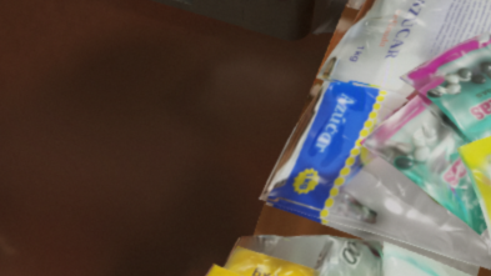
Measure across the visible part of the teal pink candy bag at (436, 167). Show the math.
Real size ≈ 6.6 cm
Edges: (421, 188), (462, 133)
Apparent size = √((462 - 421)² + (188 - 133)²) = 69 px
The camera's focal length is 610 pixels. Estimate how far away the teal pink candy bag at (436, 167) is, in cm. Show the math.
Distance from the camera = focal length · real size / apparent size = 610 · 6.6 / 69 = 58.3 cm
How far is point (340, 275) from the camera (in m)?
0.57
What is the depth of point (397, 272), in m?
0.57
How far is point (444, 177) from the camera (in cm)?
55.7
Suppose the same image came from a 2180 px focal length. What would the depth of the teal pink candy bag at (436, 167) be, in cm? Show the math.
Distance from the camera = focal length · real size / apparent size = 2180 · 6.6 / 69 = 208.5 cm
